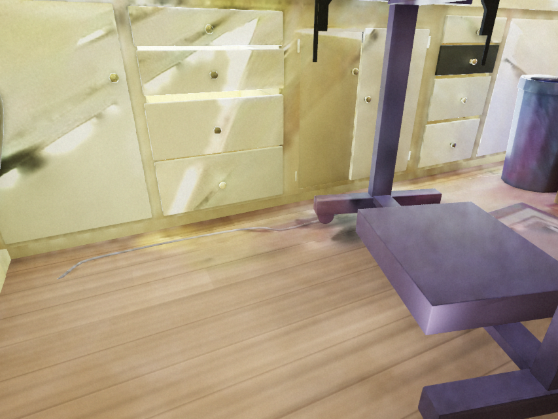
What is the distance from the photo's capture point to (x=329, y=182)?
1.736 m

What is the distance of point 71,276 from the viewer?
1.294 m

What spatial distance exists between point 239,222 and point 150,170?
1.421ft

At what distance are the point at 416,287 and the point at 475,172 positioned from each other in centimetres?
160.8

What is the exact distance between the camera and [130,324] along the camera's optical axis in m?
1.090

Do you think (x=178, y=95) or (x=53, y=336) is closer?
(x=53, y=336)

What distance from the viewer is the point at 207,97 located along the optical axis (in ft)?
5.849

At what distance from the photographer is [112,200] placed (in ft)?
4.466

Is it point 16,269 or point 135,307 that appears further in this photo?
point 16,269

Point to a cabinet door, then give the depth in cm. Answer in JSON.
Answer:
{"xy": [320, 103], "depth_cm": 153.7}

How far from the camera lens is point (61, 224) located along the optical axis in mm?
1327

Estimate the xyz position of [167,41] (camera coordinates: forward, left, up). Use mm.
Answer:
(1203, 359, 545)

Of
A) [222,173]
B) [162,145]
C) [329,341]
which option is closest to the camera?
[329,341]

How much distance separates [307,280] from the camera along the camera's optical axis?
4.120 feet

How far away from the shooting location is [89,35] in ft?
3.692

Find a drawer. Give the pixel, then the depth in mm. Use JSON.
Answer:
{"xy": [152, 24], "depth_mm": 1166}

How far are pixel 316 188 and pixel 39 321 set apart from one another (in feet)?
3.789

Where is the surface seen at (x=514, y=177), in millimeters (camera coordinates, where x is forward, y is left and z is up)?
(1930, -1300, 175)

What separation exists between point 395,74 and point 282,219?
0.754 metres
